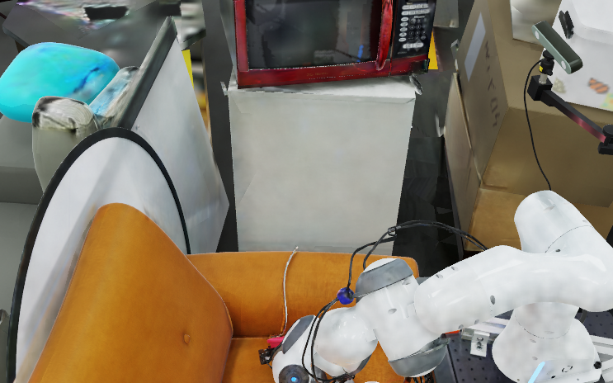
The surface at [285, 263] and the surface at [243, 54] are 0.6 metres apart.
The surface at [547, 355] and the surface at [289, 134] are 0.8 metres apart.
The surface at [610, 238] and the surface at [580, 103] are 0.9 metres apart.
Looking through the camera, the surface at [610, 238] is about 2.9 metres away.
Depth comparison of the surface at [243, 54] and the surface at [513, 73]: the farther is the surface at [513, 73].
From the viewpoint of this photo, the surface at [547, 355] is 1.3 metres away.
